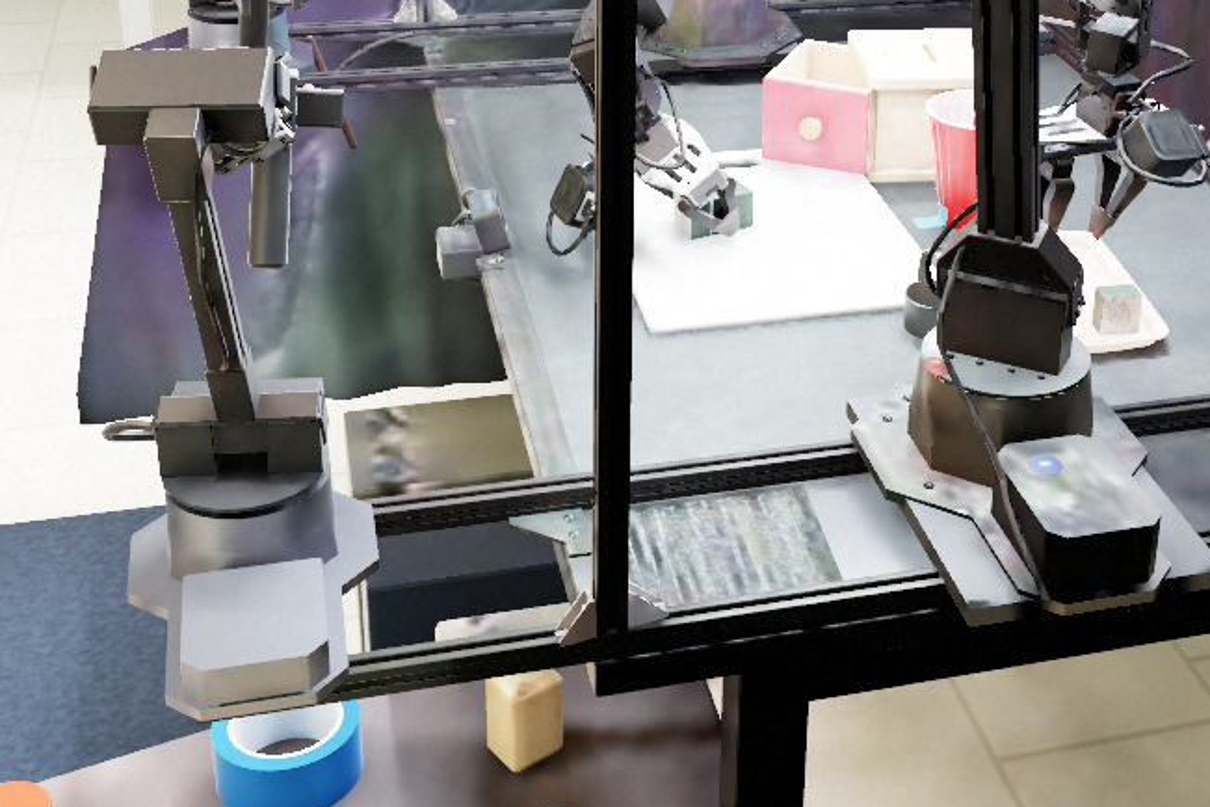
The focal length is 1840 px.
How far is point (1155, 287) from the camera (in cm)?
169.6
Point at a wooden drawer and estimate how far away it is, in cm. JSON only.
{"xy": [835, 132], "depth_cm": 185.8}
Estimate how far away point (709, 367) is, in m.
1.514
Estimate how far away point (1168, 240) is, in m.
1.791
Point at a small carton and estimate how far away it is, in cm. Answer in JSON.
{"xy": [532, 709], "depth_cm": 133.5}
